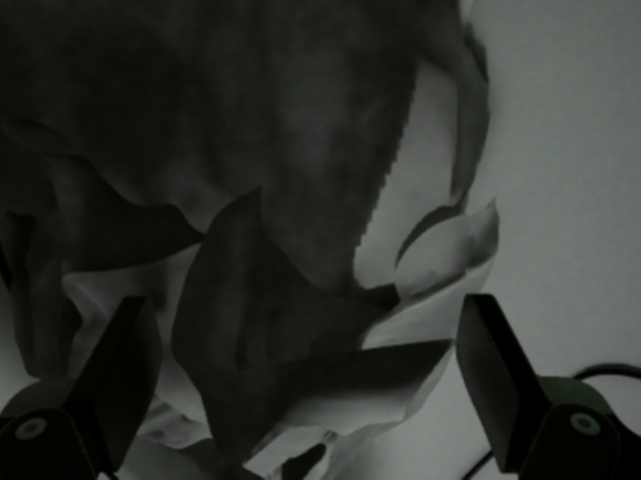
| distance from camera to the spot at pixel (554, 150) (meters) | 0.208 |
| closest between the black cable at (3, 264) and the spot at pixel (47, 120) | spot at pixel (47, 120) |
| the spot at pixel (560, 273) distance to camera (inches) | 9.5 |
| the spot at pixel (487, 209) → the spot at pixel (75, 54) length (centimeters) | 13.0 |
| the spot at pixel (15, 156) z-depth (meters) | 0.174 |
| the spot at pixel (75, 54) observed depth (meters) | 0.099 |
